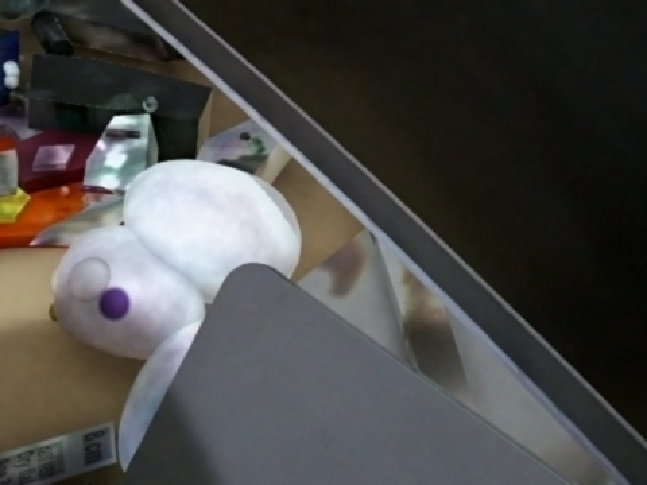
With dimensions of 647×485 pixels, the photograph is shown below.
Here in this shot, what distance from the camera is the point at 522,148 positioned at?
33.3cm

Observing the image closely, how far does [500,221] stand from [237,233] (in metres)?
0.14

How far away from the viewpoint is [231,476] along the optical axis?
1.048 ft

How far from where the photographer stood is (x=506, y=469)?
11.17 inches

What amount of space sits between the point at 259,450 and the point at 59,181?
10.21 inches

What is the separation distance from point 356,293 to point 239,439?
0.693ft

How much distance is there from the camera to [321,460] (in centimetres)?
30.7

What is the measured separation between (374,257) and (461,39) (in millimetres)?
210

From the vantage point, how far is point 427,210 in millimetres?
371

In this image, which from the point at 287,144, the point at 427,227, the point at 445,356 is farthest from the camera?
the point at 445,356

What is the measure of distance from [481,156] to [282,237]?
141mm

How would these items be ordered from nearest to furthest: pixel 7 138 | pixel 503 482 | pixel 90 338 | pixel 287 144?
pixel 503 482 < pixel 287 144 < pixel 90 338 < pixel 7 138

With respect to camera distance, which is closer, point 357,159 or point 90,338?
point 357,159

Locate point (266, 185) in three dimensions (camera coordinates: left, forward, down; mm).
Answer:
(19, 490, -19)

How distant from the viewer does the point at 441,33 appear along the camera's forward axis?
35.0 centimetres

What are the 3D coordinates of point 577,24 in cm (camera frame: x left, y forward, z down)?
(-5.2, 30.8, -4.5)

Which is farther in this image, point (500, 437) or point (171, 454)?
point (171, 454)

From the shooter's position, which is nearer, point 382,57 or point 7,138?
point 382,57

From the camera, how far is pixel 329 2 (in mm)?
388

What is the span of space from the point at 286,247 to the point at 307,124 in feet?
0.24

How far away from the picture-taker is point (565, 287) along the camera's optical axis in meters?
0.33

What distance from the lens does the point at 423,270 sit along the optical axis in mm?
379

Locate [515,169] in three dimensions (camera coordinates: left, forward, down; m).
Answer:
(-0.043, 0.336, -0.016)
